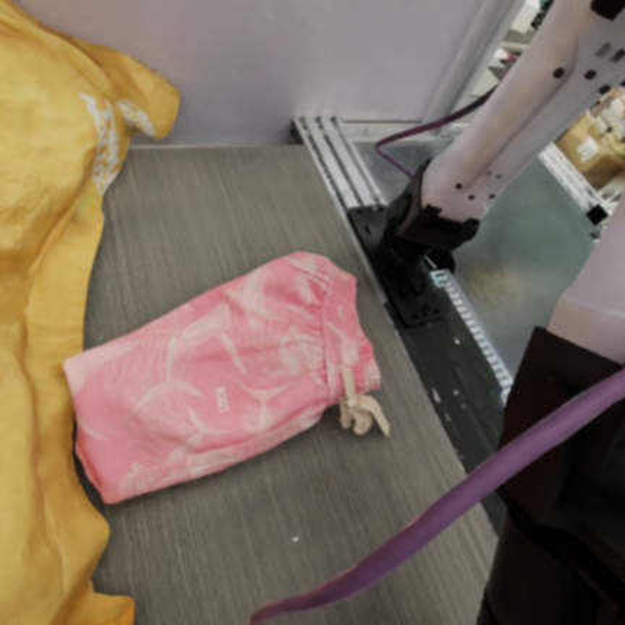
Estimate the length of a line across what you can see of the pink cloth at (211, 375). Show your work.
Real span ≈ 26.8 cm
Opposite edges: (73, 409), (365, 338)
Apparent span = √((365 - 73)² + (409 - 338)²) = 301 px
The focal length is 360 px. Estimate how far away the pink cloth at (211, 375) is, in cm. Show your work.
Depth = focal length × real span / apparent span = 360 × 26.8 / 301 = 32.1 cm
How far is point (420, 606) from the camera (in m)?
0.319
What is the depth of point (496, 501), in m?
0.381
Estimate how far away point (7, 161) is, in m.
0.318
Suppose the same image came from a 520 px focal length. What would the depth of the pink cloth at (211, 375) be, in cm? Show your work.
Depth = focal length × real span / apparent span = 520 × 26.8 / 301 = 46.3 cm
